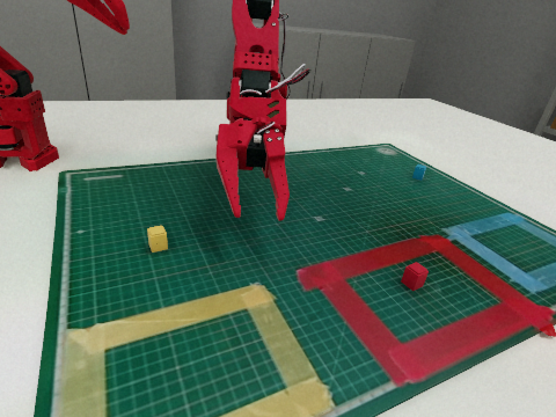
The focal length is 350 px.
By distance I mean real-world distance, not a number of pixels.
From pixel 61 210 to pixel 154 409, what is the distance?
28.4 cm

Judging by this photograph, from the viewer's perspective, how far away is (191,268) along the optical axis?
34.8 centimetres

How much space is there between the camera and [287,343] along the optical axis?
0.280 meters

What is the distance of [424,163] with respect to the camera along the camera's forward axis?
2.157ft

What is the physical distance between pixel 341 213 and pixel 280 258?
0.435ft

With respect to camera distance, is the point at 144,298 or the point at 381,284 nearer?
the point at 144,298

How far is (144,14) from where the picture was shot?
1.790 meters

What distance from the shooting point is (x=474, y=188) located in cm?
58.1

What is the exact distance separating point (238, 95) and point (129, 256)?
0.203 meters

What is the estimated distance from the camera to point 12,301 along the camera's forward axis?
0.973ft

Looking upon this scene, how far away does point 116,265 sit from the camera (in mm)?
341

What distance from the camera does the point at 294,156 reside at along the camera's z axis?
0.627m

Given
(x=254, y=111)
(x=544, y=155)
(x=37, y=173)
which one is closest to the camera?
(x=254, y=111)

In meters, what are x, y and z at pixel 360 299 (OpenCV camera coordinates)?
(0.078, 0.085, 0.330)

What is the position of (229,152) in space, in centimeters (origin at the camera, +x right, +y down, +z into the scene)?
(-4.7, -5.5, 34.9)

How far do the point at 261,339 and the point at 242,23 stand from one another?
1.197 feet

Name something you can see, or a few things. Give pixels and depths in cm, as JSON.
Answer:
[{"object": "yellow block", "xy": [159, 235], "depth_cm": 35.5}, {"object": "red block", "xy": [414, 280], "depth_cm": 34.1}]

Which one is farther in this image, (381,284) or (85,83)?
(85,83)
